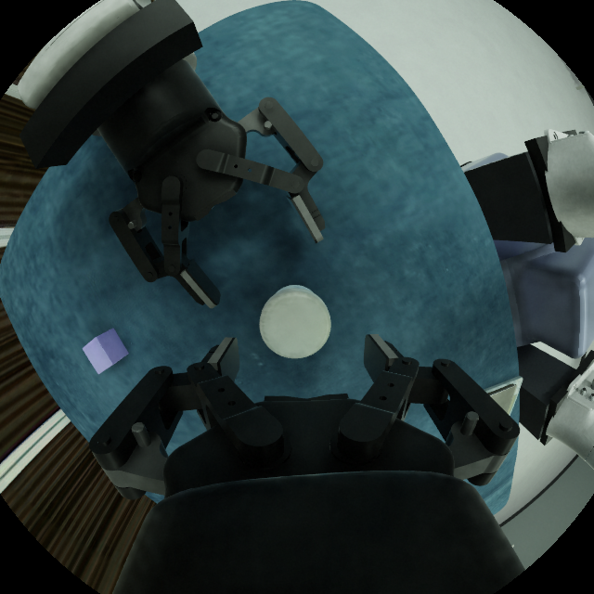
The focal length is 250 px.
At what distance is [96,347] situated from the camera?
8.00 inches

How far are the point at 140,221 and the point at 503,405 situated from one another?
485 millimetres

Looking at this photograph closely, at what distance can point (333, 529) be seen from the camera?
1.7cm

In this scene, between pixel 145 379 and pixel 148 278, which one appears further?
pixel 148 278

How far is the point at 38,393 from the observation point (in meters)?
0.35

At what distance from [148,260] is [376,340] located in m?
0.16

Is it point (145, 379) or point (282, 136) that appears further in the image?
point (282, 136)

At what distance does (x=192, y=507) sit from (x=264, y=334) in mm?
162

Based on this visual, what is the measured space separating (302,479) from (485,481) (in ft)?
0.26

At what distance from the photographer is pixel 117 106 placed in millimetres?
67

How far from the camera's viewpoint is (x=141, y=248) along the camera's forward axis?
144mm

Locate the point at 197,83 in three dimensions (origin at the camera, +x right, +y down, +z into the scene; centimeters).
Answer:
(-5.8, -12.5, 9.7)

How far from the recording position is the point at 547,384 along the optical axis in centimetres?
33.1

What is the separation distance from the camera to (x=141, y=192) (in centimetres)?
12.7

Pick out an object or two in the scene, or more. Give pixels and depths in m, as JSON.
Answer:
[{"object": "purple cube", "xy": [103, 354], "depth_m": 0.205}]

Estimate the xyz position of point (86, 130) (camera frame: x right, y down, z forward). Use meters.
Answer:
(-0.098, -0.077, 0.065)

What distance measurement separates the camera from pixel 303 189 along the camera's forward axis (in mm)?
152

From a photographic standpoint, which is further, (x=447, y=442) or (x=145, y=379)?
(x=145, y=379)
